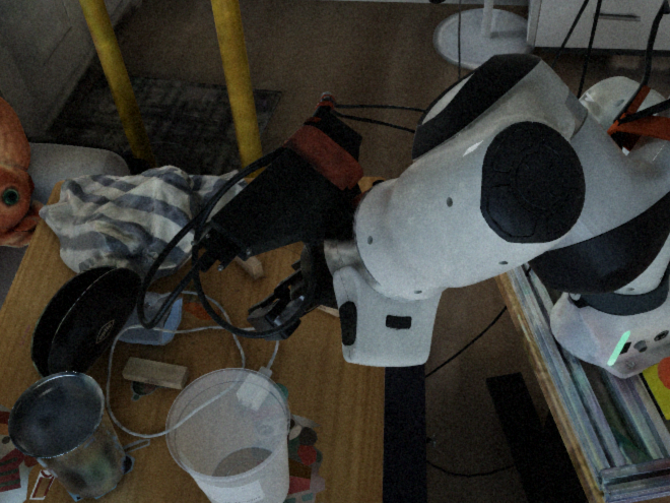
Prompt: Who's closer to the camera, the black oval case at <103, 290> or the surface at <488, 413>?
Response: the black oval case at <103, 290>

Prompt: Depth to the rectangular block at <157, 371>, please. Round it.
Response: 86 cm

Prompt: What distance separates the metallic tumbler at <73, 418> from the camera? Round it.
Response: 78 cm

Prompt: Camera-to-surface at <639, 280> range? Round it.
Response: 96 cm

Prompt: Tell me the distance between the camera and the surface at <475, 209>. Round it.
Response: 41 cm

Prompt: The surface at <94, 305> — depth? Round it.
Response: 84 cm

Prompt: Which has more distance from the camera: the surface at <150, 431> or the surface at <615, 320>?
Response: the surface at <615, 320>

